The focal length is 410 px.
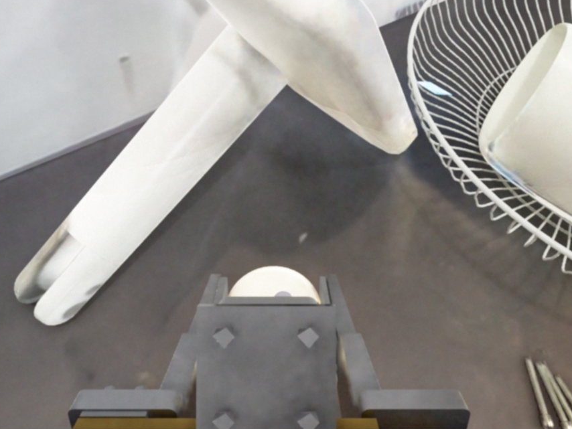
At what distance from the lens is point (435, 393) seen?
0.11 meters

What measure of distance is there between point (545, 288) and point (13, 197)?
0.46m

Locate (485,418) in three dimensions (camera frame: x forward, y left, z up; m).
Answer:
(0.283, -0.133, -0.136)

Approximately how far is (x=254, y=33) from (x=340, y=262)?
0.19m

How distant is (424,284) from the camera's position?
0.33 m

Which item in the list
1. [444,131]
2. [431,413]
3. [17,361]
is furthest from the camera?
[444,131]

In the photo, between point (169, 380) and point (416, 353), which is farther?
point (416, 353)

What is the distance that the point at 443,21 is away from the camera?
520 millimetres

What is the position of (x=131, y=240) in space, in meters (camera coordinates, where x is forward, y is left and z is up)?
(0.307, 0.115, -0.019)

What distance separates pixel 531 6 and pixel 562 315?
0.43 m

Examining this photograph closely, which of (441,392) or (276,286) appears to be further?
(276,286)

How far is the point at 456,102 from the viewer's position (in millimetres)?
442

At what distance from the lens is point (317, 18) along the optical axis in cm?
20.2

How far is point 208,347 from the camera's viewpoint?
8.1cm

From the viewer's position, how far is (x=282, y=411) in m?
0.08

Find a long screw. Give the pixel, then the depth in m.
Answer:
(546,423), 0.277 m

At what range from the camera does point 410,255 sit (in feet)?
1.14

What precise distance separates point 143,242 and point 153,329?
77 millimetres
